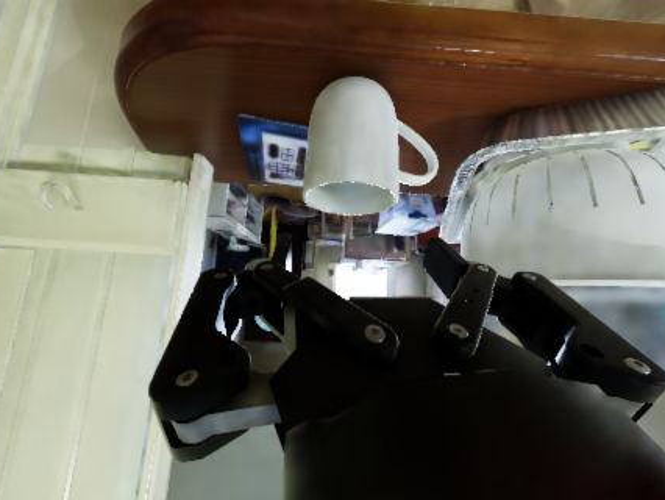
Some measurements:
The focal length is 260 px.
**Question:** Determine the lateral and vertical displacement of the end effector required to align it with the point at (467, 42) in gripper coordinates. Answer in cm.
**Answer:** To line the gripper up with the point at (467, 42) in its own frame, it should move 9.0 cm right and 12.1 cm up.

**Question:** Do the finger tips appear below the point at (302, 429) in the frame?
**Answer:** No.

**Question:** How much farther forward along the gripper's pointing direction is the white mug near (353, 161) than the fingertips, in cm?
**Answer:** 4.0 cm ahead.

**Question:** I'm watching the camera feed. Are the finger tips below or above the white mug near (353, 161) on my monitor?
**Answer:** The finger tips appear below the white mug near (353, 161) in the image.

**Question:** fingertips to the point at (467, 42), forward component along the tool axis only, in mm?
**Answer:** Estimated 78 mm.

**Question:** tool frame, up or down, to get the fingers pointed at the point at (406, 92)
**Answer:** In the end effector's frame, the vertical direction toward the point at (406, 92) is up.

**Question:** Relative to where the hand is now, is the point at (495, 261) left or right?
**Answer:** I'm going with right.

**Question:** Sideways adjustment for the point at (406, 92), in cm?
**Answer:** 5.9 cm right, approximately.

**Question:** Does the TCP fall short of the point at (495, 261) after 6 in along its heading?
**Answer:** No.

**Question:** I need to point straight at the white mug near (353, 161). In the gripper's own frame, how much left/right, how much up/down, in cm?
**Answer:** To center the white mug near (353, 161) on the tool axis, the gripper moves 0.2 cm right and 4.4 cm up.

